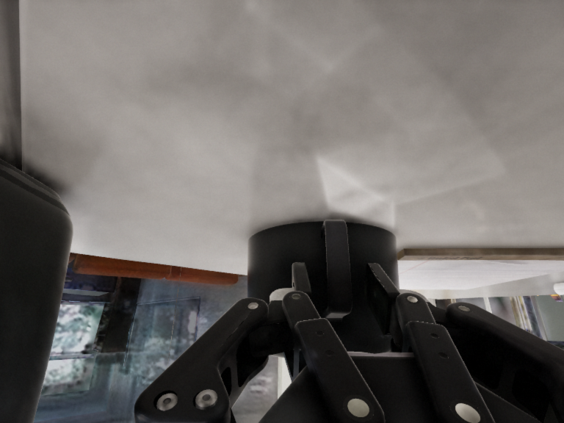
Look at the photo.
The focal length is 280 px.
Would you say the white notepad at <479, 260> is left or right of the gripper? right
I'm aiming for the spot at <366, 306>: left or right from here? right
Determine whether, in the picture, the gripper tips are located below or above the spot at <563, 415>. above
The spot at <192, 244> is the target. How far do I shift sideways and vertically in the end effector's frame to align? left by 114 mm / down by 13 mm
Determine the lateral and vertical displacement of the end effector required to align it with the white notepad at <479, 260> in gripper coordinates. right by 165 mm / down by 36 mm
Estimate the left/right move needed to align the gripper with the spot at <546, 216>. right by 139 mm
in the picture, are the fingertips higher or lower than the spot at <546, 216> lower
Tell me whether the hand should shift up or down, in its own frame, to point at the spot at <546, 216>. up
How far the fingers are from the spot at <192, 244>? 147 mm
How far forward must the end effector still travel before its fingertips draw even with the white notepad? 111 mm
